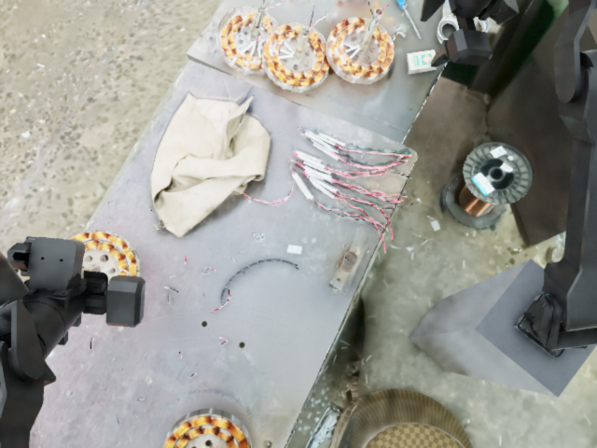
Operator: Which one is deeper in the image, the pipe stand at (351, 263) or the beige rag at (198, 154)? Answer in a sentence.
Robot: That's the beige rag.
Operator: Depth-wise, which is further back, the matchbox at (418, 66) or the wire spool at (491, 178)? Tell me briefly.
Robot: the wire spool
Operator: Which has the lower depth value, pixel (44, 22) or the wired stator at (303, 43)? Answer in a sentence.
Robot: The wired stator at (303, 43) is nearer.
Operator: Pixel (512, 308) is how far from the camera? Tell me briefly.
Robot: Around 66.5 centimetres.
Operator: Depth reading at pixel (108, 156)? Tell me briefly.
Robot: Looks like 183.3 centimetres.
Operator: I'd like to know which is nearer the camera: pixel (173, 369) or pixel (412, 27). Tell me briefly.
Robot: Going with pixel (173, 369).
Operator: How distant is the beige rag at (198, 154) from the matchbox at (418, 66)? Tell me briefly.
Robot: Roughly 42.0 centimetres.
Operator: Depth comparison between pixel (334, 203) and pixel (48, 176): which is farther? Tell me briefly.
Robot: Farther: pixel (48, 176)
